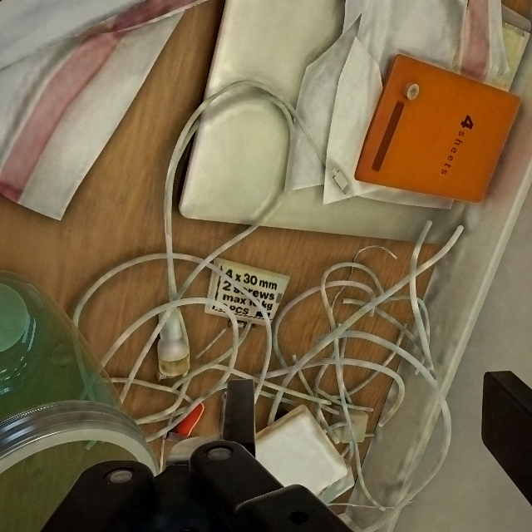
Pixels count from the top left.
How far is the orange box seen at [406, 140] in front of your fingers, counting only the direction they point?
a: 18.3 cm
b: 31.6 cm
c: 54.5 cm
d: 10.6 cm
b

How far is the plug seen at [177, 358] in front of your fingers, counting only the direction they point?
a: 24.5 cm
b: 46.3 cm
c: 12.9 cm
a

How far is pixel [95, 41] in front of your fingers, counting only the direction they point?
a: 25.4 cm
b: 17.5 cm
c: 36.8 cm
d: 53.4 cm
b

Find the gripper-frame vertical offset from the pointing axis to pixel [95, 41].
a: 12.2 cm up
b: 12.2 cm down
a

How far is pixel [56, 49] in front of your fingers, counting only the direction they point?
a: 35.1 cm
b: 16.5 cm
b

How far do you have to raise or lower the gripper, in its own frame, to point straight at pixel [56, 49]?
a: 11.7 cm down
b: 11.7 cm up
b

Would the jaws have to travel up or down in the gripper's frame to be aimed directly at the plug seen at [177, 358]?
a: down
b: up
a

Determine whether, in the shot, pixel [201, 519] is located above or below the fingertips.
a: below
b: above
a

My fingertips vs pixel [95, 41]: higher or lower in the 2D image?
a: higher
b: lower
b

